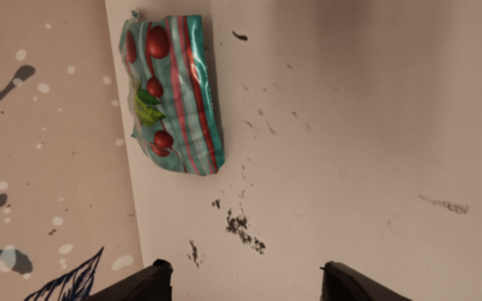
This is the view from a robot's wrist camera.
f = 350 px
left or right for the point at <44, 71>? left
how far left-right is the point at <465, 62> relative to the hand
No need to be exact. right: 4 inches
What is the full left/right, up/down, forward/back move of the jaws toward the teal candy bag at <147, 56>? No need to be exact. left: 3 inches, up: 2 inches, forward: 7 inches
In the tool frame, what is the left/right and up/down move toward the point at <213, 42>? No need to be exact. left: 1 inch, up: 3 inches
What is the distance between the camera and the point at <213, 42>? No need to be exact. 10 inches
